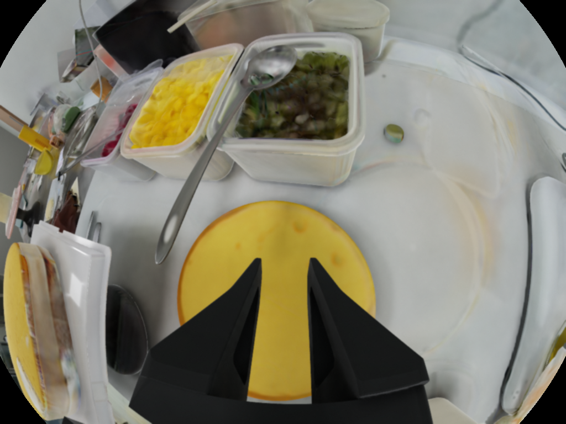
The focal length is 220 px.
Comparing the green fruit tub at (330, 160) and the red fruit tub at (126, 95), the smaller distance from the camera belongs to the green fruit tub.
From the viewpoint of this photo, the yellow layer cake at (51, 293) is 5 inches away.
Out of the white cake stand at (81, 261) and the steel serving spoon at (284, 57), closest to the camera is the white cake stand.
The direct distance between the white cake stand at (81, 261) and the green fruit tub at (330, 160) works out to 10 inches.
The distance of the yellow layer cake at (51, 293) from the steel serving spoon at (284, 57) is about 16 inches.
